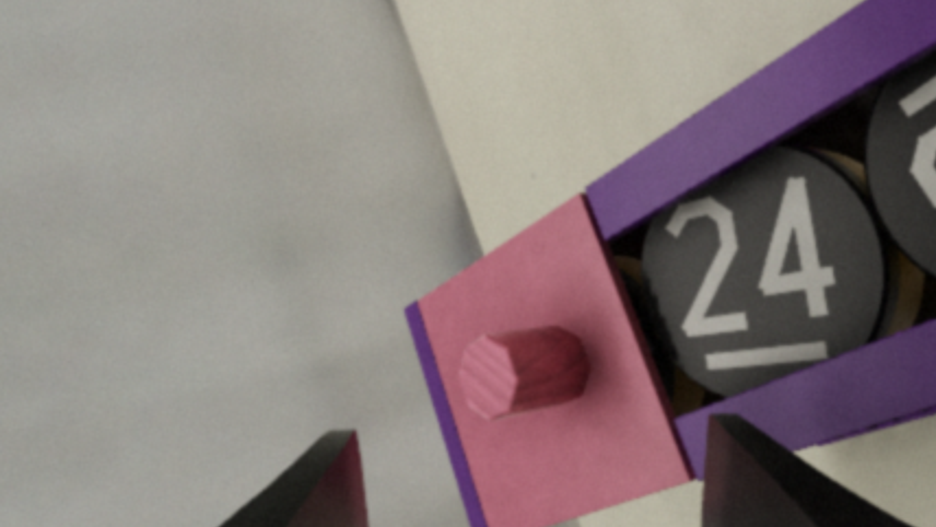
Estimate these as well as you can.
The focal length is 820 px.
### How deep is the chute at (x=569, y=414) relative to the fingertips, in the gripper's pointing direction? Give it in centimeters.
5.1

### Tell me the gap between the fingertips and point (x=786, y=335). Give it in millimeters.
57

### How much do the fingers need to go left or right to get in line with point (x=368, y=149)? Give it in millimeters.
left by 86

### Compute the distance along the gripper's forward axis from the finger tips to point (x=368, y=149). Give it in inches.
15.0

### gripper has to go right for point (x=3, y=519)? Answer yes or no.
No

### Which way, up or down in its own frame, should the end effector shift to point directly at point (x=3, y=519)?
down

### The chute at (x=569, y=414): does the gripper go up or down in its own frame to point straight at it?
down

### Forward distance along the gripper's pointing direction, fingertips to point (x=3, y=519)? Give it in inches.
8.4

